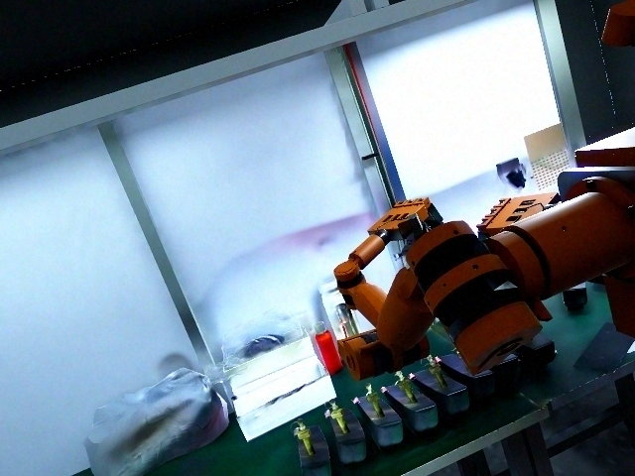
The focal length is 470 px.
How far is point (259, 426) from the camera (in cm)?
118.6
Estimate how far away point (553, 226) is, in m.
0.561
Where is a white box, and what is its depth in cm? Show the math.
Pixel: (262, 421)
Edge pixels: (237, 421), (329, 375)
Size in the image = √((329 - 237)² + (421 - 375)²) = 103 px
Actual size ≈ 25.8 cm
Distance from the camera = focal length · actual size / size in the image = 470 · 25.8 / 103 = 117.7 cm
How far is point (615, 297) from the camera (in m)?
0.706
